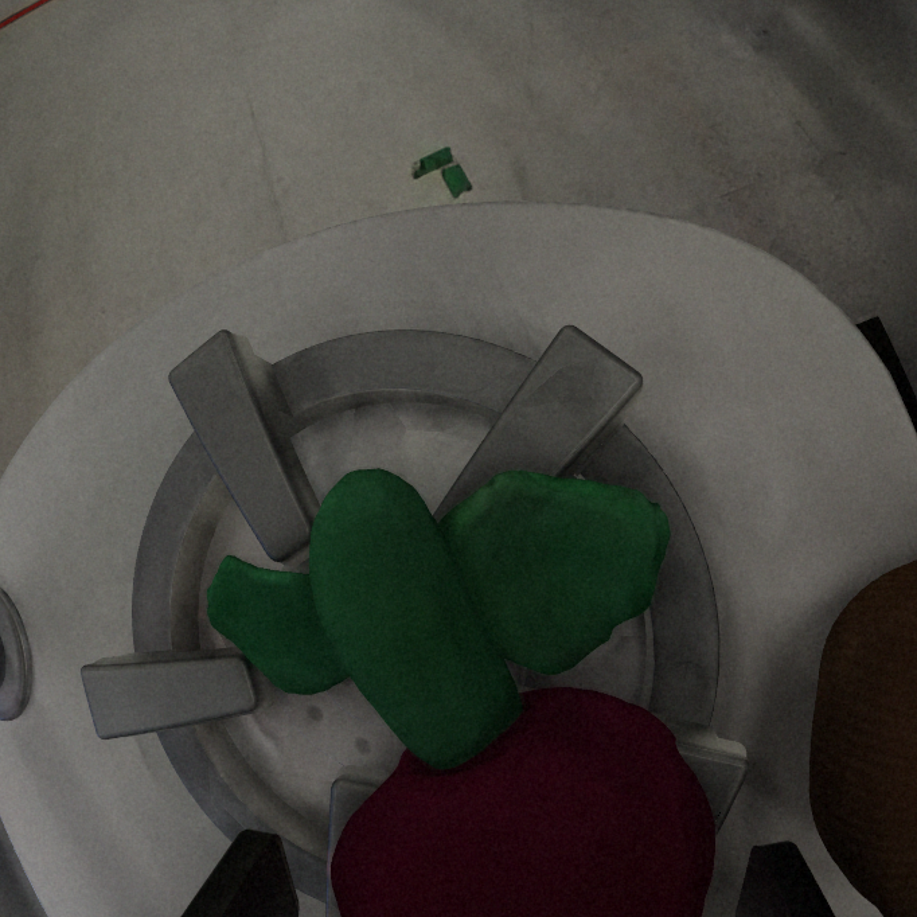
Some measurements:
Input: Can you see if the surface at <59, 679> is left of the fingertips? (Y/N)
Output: Y
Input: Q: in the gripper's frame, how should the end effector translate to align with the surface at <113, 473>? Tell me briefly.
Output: 110 mm left and 59 mm up should do it.
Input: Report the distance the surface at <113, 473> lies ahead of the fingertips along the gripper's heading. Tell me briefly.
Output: Approximately 53 mm.
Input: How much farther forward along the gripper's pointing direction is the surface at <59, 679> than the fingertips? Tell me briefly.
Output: About 41 mm, forward only.
